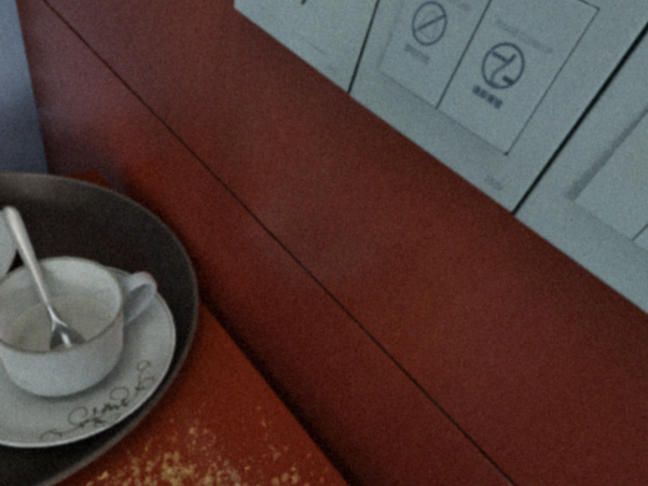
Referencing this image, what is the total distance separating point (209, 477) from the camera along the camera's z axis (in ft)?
0.944

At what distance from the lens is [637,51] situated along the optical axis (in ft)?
0.396

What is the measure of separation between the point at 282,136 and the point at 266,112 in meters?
0.017

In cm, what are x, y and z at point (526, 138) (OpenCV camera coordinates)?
(6.8, -3.5, 15.0)

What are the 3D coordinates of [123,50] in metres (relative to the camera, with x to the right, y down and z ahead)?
(-0.156, -0.151, 0.351)

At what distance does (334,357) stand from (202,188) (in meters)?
0.159

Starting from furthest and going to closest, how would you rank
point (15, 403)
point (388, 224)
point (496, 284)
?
point (15, 403) > point (388, 224) > point (496, 284)

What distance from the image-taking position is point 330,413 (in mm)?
318

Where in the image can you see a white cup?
(69,364)

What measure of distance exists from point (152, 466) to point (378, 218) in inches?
8.43

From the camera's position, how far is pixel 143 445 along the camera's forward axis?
29.1 cm

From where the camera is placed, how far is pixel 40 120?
586 mm

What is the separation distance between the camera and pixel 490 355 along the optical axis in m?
0.201

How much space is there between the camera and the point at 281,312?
319mm

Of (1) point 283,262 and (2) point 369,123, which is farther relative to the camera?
(1) point 283,262

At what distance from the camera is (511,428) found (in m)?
0.206

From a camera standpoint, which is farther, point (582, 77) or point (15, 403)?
point (15, 403)

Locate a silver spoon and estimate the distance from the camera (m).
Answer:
(11, 214), 0.275 m
